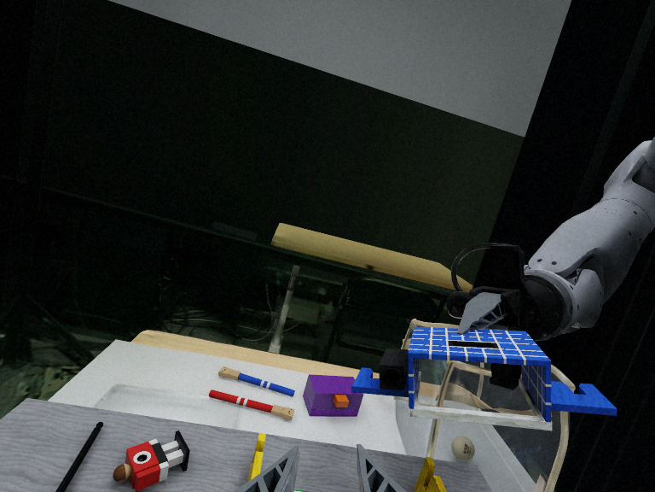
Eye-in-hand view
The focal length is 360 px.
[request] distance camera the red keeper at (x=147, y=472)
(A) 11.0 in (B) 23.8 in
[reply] A
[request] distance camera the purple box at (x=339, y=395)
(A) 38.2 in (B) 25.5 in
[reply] B
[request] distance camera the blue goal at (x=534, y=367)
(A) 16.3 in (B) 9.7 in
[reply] B
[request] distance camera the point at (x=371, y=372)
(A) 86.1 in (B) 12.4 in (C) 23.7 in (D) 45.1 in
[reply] B
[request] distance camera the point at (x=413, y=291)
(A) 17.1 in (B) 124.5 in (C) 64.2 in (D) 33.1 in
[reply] C
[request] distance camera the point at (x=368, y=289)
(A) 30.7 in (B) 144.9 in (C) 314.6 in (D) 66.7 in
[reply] D
